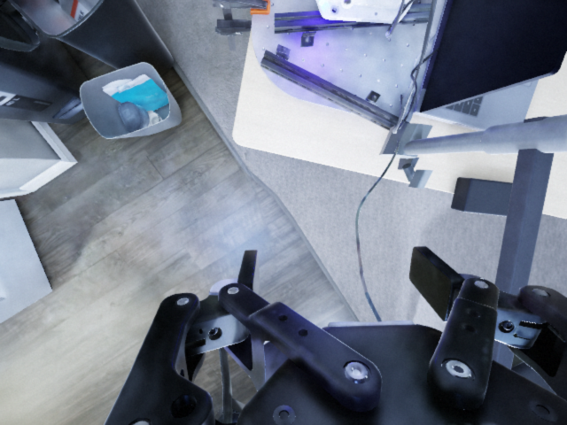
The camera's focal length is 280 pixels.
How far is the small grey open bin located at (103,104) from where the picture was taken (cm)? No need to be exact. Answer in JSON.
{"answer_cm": 104}
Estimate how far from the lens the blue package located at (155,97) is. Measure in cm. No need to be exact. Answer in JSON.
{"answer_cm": 114}
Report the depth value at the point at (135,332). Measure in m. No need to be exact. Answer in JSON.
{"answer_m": 1.42}
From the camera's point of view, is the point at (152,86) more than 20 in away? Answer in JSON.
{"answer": true}
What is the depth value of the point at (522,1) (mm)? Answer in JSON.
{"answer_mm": 378}
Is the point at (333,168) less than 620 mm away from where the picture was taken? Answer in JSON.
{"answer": false}
